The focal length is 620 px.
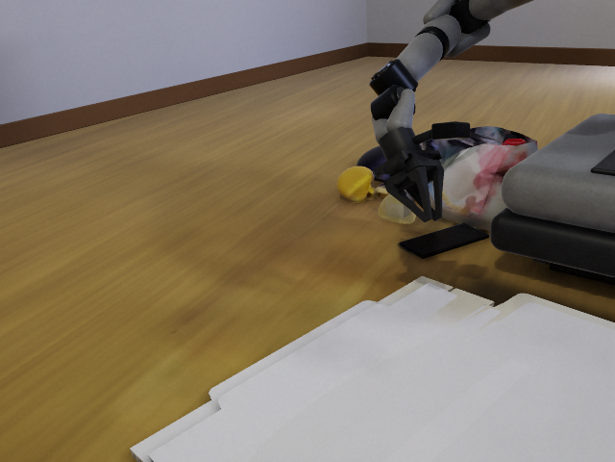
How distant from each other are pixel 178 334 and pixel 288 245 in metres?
0.355

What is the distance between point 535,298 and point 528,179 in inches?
7.54

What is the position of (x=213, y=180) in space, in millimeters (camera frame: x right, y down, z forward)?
(-257, -138, 1695)

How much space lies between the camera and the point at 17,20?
2158 mm

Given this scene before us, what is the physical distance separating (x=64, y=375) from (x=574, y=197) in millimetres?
807

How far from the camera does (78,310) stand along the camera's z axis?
107.0cm

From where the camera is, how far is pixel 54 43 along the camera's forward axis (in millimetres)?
2273

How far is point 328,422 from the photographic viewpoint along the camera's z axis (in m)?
0.747

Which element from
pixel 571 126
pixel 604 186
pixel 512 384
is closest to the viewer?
pixel 512 384

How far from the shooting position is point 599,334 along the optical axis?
879 mm

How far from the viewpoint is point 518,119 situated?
2.093m

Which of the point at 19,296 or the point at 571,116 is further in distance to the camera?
the point at 571,116

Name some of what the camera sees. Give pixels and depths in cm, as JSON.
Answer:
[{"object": "yellow rounded toy", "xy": [355, 187], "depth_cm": 145.5}, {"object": "black phone", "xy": [455, 233], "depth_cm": 124.6}]

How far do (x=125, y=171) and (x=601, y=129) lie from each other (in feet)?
4.175

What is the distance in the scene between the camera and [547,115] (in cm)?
212.9

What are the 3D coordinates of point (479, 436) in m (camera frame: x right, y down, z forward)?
(0.196, 0.235, 0.708)

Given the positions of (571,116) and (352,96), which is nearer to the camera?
(571,116)

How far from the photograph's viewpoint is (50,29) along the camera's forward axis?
88.63 inches
